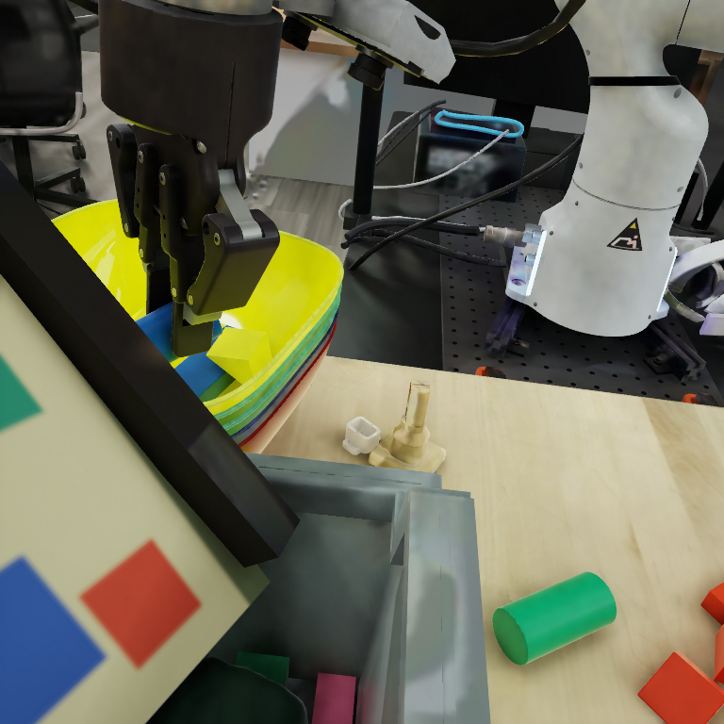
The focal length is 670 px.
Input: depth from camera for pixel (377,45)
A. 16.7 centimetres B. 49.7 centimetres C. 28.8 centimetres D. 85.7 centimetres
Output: C
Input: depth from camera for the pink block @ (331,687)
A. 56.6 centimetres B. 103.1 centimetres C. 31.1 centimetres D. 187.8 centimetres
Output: C
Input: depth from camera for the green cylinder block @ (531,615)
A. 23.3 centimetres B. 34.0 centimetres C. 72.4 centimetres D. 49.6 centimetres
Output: B
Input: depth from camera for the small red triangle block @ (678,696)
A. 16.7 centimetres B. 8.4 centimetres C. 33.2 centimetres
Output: C
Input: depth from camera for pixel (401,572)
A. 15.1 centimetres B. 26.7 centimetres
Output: B
